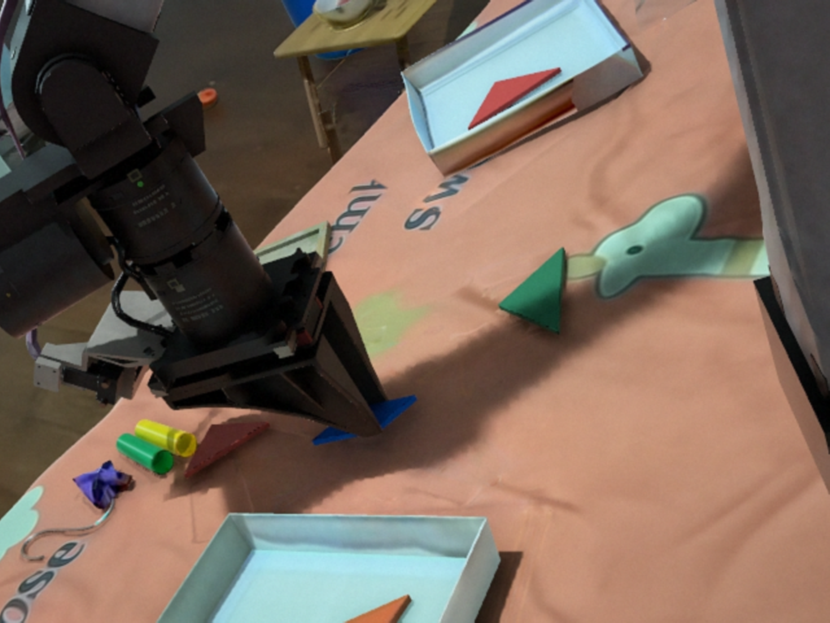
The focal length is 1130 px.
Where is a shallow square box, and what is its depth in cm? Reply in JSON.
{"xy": [442, 101], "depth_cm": 95.0}
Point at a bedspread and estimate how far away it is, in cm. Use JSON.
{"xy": [411, 181], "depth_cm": 88.0}
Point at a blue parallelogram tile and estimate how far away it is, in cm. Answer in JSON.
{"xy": [384, 412], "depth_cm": 65.4}
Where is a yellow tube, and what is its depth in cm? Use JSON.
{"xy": [151, 432], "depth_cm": 75.3}
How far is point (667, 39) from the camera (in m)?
0.835
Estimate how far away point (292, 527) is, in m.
0.605
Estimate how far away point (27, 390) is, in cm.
196.0
